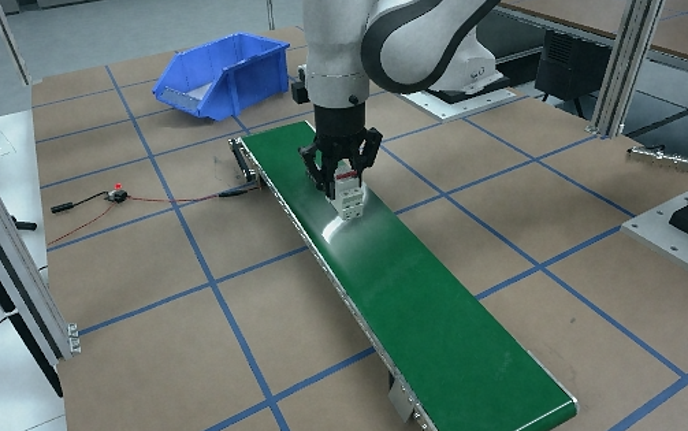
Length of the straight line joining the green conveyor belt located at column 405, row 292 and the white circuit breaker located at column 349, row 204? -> 17 cm
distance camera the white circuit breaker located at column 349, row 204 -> 78 cm
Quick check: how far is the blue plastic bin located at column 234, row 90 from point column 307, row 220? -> 59 cm
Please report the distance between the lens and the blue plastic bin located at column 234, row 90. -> 125 cm
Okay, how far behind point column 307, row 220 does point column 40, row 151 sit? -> 36 cm
